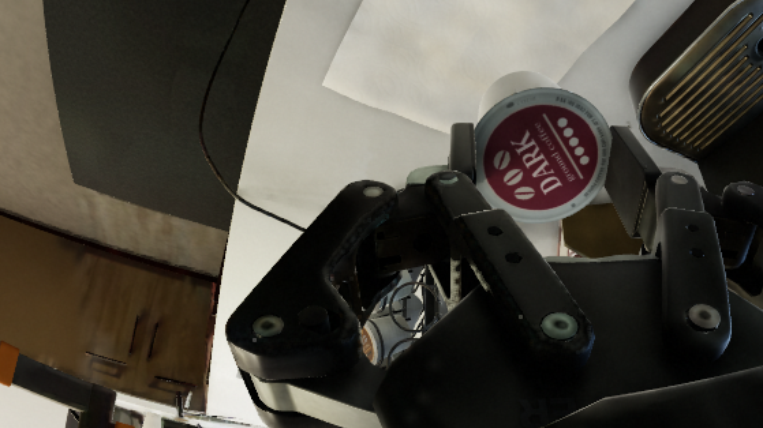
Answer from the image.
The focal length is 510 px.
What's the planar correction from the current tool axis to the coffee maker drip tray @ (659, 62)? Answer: 14.0 centimetres right, 2.9 centimetres down
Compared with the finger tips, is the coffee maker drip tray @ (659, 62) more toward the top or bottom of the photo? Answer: top
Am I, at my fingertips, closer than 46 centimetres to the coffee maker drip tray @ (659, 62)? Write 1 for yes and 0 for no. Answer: 1
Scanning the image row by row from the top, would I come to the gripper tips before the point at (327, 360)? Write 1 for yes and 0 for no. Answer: 1
